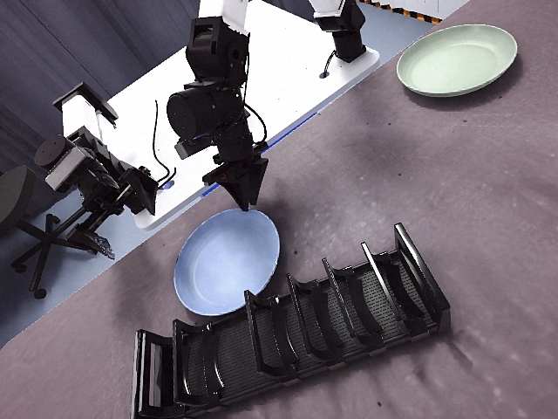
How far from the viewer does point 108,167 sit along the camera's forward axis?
66.5 cm

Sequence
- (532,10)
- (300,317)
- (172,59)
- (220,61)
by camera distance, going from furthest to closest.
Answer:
(172,59) → (532,10) → (220,61) → (300,317)

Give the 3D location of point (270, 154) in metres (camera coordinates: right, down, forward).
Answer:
(-0.017, -0.114, 0.709)

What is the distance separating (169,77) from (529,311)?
112.7cm

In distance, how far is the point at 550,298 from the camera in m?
0.385

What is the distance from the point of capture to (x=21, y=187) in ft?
5.712

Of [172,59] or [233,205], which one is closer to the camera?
[233,205]

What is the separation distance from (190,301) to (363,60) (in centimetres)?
63.1

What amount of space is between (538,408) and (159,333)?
509 millimetres

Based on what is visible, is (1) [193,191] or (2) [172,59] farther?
(2) [172,59]

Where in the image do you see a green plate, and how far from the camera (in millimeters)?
[488,54], 629 millimeters

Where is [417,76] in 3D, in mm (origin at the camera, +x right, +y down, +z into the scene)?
(273, -262, 669)

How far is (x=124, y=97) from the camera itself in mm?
1173

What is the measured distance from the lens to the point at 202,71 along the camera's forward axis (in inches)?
19.24

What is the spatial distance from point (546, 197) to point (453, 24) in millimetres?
469

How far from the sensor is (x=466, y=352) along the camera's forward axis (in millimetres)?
386

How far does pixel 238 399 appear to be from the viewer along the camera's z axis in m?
0.444

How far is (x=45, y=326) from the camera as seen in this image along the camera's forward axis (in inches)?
26.57

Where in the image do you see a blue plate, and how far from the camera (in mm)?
(233, 250), 595 mm

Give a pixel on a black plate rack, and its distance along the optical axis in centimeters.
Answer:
(368, 319), 43.2 centimeters
